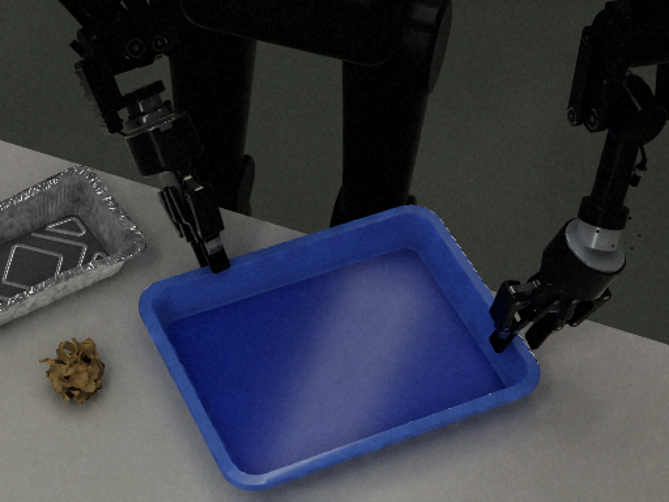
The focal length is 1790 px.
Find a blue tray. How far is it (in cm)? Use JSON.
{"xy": [246, 373], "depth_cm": 193.4}
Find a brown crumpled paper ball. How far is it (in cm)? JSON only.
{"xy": [84, 365], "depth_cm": 187.3}
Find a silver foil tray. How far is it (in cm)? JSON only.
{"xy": [73, 218], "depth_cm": 206.9}
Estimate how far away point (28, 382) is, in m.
1.91
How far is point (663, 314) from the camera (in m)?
3.04
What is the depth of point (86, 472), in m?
1.84
